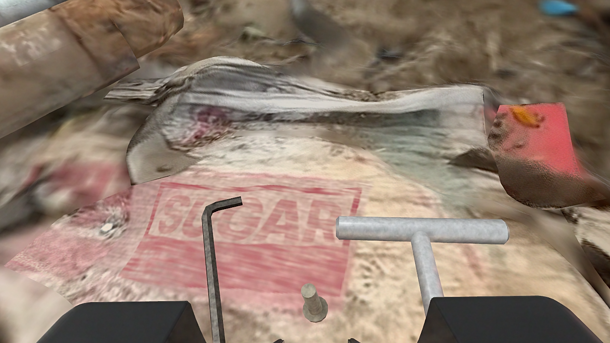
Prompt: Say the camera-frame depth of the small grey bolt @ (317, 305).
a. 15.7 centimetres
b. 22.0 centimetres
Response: a.

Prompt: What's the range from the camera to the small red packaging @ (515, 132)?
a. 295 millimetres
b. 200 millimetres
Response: a.

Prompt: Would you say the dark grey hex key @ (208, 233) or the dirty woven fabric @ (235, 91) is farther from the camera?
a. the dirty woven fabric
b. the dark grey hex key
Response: a.

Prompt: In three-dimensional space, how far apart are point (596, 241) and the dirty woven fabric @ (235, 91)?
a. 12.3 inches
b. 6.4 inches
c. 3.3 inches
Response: a.

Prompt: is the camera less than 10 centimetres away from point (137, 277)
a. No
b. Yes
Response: a.

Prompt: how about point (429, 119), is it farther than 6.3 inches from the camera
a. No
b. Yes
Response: b.

